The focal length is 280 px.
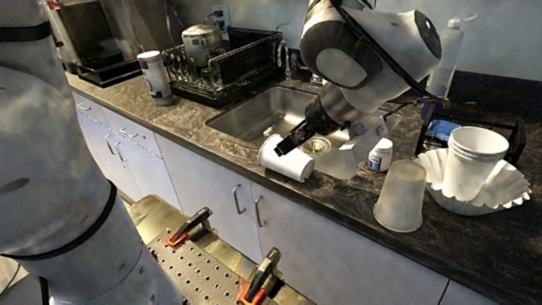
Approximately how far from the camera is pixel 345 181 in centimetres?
64.4

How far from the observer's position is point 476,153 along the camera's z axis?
0.489 m

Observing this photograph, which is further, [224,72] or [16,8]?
[224,72]

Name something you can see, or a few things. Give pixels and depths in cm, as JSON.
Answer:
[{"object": "black dish drying rack", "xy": [248, 60], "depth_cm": 104.4}, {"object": "black wire sponge rack", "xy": [520, 142], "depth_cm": 55.9}, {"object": "paper cup", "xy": [394, 202], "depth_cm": 50.0}]

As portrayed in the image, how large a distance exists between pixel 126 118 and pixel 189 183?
36.1cm

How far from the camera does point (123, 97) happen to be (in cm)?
117.1

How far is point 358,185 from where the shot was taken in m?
0.629

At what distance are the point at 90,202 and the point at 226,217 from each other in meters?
0.736

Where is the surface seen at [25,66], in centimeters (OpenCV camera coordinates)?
(-21.3, -7.5, 24.8)

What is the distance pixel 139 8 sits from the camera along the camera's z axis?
129.3 centimetres

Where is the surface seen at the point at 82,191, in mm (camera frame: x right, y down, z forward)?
(-147, 30, 221)

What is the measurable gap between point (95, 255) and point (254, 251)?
0.711 metres

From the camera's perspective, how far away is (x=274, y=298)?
49.7 centimetres

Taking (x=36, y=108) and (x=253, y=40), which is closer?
(x=36, y=108)

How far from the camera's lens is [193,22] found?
1532 mm

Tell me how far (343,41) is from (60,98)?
0.298 metres

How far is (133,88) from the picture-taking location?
1.249 m
